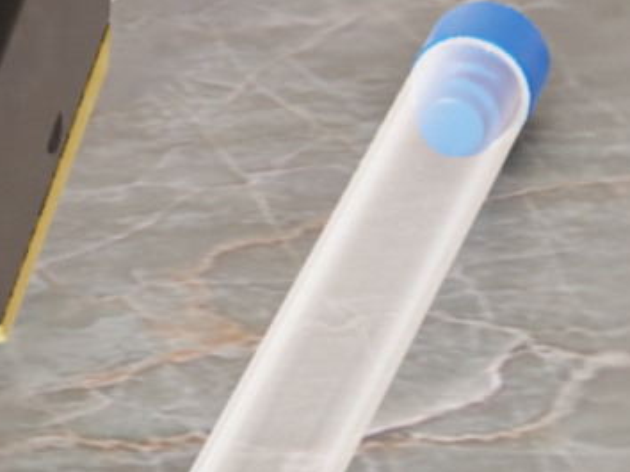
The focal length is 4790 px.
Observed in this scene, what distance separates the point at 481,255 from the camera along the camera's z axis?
55.2cm

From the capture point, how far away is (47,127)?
17.18 inches

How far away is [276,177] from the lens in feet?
1.85

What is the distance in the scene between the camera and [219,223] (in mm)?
554

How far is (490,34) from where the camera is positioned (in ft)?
1.86

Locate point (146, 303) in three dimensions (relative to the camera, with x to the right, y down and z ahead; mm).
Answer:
(-19, 8, 537)

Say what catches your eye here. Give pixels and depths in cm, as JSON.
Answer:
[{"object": "clear test tube", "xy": [449, 132], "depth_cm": 54.8}]

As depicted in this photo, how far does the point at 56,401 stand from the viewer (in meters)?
0.52

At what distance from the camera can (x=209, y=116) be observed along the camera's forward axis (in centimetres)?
57.6

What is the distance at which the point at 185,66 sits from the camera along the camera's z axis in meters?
0.59

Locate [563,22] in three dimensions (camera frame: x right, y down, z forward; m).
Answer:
(0.031, -0.027, 0.606)

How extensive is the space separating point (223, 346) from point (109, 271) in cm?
2.0
